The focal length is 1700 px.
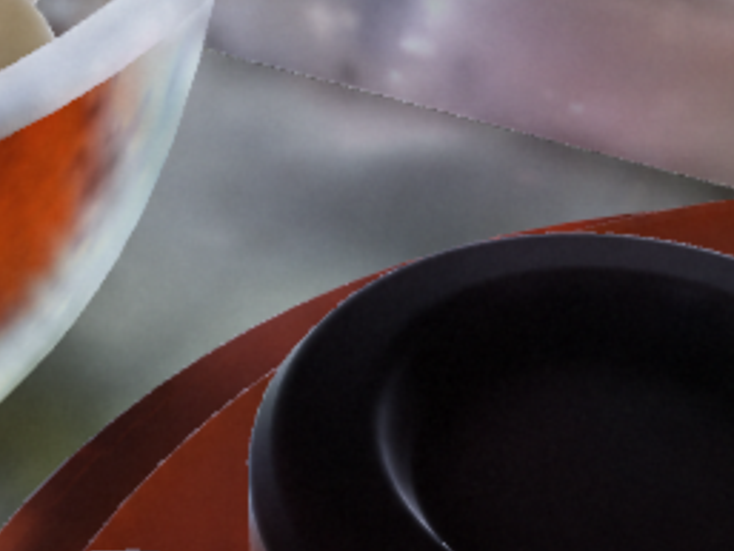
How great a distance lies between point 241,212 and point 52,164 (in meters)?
0.097

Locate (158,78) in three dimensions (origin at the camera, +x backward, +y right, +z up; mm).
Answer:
(-185, -23, 21)

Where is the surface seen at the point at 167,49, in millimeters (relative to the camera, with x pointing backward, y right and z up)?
(-184, -22, 24)

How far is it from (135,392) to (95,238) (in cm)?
4.7

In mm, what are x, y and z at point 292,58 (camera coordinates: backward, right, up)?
(-296, -13, 37)

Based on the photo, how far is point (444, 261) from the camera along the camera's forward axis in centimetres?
17.2

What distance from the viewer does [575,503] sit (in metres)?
0.154

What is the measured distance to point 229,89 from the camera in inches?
11.54

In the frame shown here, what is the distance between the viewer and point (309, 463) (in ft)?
0.483

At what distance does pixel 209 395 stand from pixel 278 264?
0.047m

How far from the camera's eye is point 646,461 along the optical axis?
0.159 meters

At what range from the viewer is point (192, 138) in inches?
11.06

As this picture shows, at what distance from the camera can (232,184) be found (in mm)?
272

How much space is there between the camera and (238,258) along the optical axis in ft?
0.842

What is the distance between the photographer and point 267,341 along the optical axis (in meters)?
0.221
